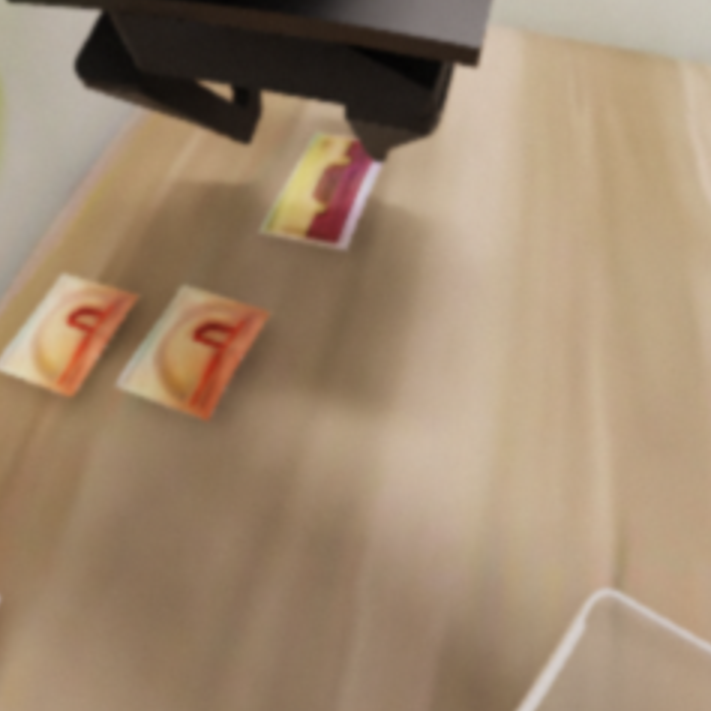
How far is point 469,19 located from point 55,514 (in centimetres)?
14.8

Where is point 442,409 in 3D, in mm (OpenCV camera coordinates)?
(23, 15, 187)

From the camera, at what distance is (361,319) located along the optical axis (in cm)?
20.6

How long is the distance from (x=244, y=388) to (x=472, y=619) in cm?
8.6

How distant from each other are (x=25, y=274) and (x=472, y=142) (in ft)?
0.566

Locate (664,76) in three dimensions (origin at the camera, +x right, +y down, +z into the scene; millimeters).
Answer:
(153, -135, 302)

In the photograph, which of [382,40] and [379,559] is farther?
[379,559]

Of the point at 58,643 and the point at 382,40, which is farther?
the point at 58,643

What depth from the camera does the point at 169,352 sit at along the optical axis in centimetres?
19.5

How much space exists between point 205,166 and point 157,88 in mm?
96

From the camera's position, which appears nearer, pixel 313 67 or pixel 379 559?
pixel 313 67

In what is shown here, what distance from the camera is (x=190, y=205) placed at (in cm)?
23.6

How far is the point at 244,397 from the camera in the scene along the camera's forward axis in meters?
0.188

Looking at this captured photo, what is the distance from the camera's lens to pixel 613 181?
248 millimetres

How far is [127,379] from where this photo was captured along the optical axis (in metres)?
0.189

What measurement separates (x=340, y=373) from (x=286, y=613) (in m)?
0.069

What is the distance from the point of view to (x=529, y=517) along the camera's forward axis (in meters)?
0.167

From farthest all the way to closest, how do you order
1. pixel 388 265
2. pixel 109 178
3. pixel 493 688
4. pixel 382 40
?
pixel 109 178, pixel 388 265, pixel 493 688, pixel 382 40

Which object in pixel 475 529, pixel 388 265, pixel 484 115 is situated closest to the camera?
pixel 475 529

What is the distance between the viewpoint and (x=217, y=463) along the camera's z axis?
17.6 cm

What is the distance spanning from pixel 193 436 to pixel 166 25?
0.337 ft

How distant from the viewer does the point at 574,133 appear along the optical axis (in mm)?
267

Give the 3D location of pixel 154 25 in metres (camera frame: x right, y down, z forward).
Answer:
(-0.041, -0.065, 0.126)
